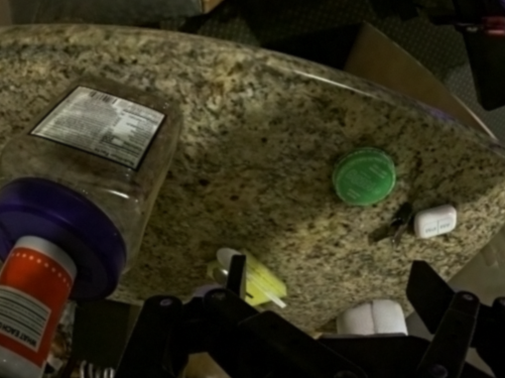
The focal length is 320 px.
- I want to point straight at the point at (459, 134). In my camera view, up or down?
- up
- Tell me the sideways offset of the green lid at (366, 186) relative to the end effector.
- right: 75 mm
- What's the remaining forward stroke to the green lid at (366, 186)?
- approximately 184 mm
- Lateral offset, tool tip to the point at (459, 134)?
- right: 179 mm
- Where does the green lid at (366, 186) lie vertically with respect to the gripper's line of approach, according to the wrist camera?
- up: 7 mm
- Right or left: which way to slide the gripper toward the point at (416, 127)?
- right
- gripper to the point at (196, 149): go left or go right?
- left
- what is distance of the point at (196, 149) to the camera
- approximately 326 mm
